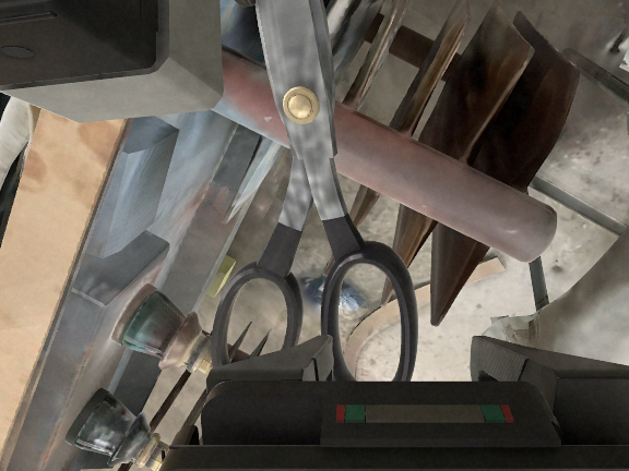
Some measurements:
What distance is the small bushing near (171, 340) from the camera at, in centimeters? 47.5 cm
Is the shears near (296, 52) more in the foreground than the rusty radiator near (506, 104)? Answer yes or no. yes
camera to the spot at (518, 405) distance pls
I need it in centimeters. 11.7 cm
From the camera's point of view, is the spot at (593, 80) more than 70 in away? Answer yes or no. no
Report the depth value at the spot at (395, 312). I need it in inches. 57.5 in
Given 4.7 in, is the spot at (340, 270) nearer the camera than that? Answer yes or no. no
